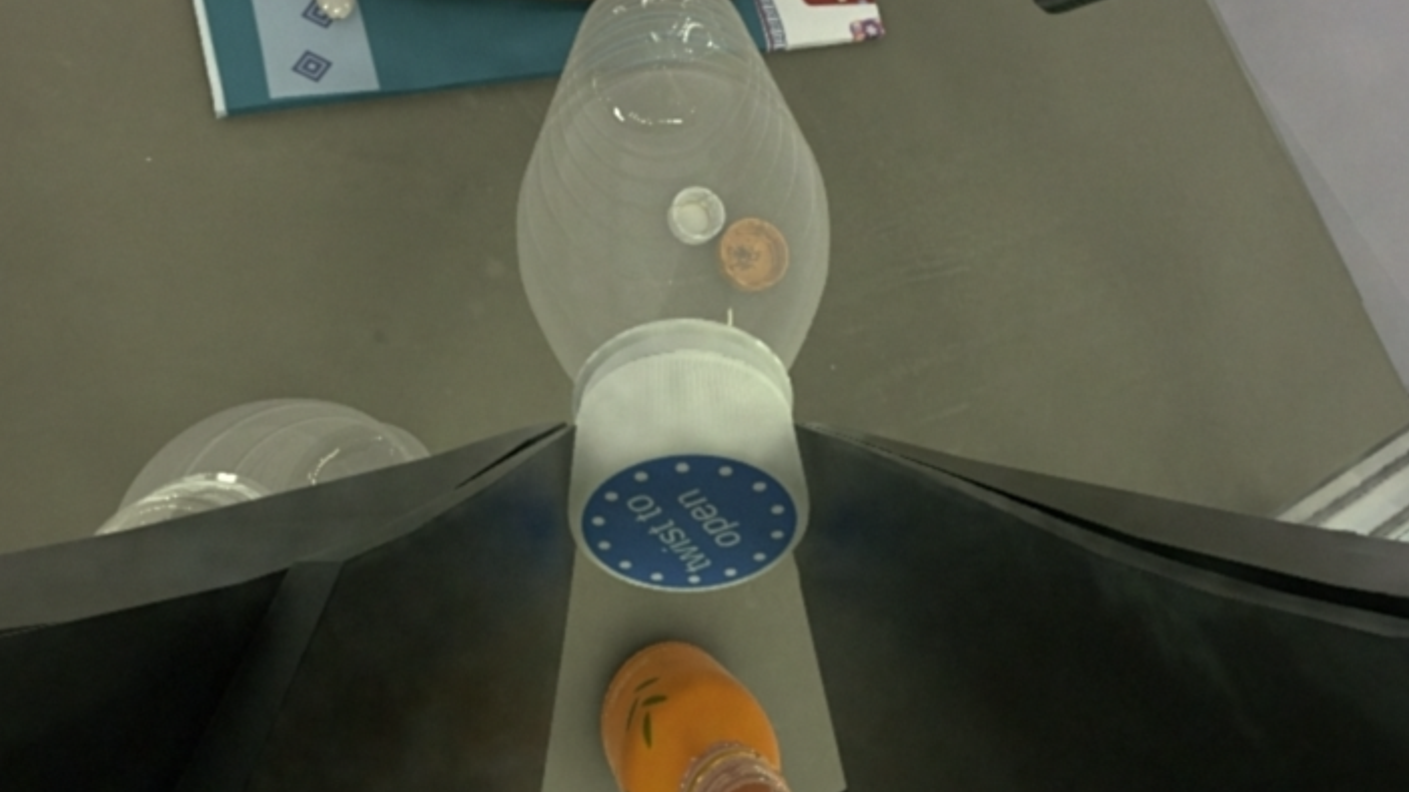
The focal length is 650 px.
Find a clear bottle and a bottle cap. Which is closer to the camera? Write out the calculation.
Clear bottle: at (708, 193), depth ≈ 10.2 cm
Bottle cap: at (644, 460), depth ≈ 7.2 cm
Comparison: 7.2 < 10.2
Closer to the camera: bottle cap
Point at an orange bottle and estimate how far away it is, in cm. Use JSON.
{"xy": [720, 782], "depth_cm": 21.8}
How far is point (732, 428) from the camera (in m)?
0.074
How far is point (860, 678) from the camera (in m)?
0.062
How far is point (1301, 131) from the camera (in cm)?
54.4
